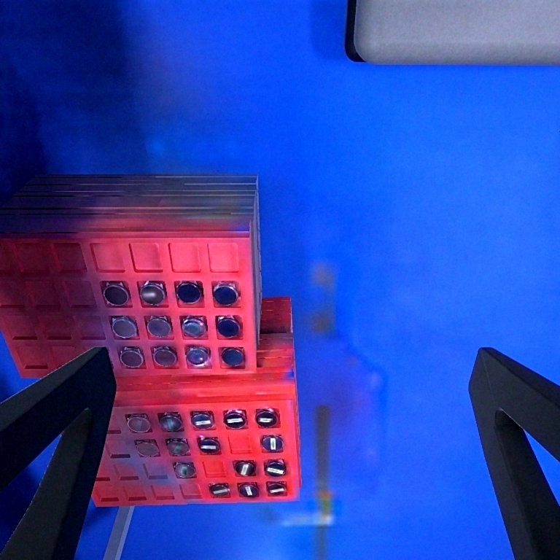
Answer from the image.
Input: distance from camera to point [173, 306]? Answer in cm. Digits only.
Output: 89.3
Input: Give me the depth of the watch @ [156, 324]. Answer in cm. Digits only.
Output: 91.2
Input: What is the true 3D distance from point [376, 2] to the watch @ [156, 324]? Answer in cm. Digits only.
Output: 66.2
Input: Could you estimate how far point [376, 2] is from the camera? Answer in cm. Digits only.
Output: 70.6
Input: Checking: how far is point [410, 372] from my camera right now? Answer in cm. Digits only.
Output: 138.2
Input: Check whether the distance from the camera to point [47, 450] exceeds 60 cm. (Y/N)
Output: Y
